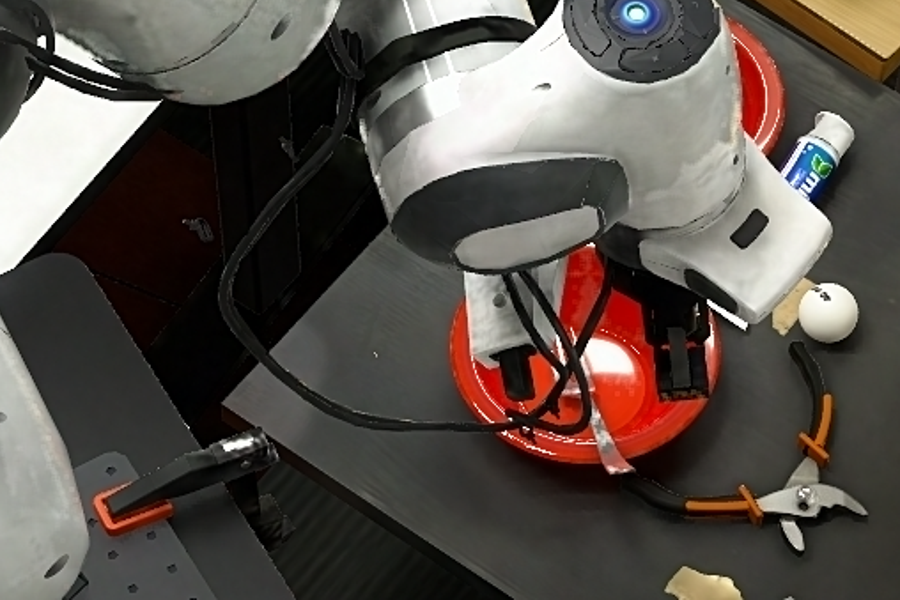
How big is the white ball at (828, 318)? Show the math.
Actual size: about 4.0 cm
Edges: (828, 283), (828, 343)
Size in pixels = 343 - 283 = 60 px
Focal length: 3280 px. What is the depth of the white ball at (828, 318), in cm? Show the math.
Distance = focal length * actual size / size in pixels = 3280 * 4.0 / 60 = 218.7 cm
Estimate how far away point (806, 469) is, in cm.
215.5
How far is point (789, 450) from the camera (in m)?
2.171
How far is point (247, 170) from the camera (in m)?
2.863
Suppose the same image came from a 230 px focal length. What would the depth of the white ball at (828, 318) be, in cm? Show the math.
Distance = focal length * actual size / size in pixels = 230 * 4.0 / 60 = 15.3 cm
